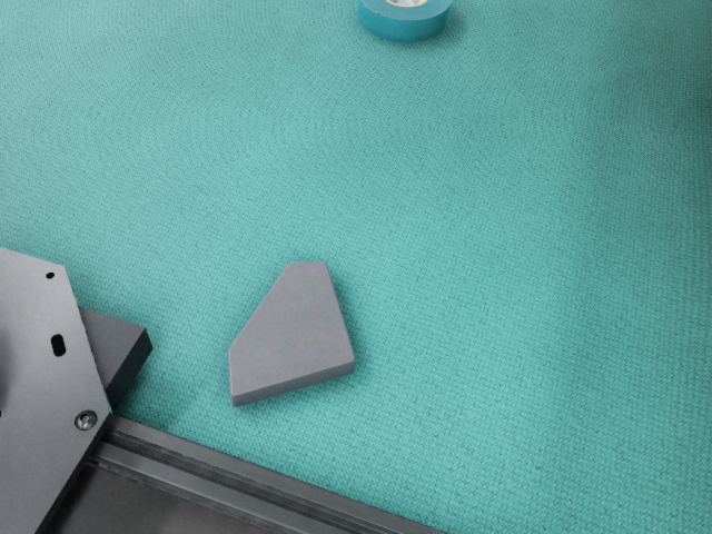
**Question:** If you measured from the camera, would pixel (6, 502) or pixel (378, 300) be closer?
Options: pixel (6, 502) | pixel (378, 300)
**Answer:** pixel (6, 502)

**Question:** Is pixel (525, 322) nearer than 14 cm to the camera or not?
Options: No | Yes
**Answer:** No

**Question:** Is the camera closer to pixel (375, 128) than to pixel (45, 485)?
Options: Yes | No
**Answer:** No

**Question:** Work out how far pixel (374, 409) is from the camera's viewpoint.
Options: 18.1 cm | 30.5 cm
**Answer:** 30.5 cm

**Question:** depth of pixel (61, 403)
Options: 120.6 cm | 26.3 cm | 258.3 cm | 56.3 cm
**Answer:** 26.3 cm

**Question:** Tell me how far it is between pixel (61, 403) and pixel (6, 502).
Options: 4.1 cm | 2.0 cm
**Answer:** 4.1 cm

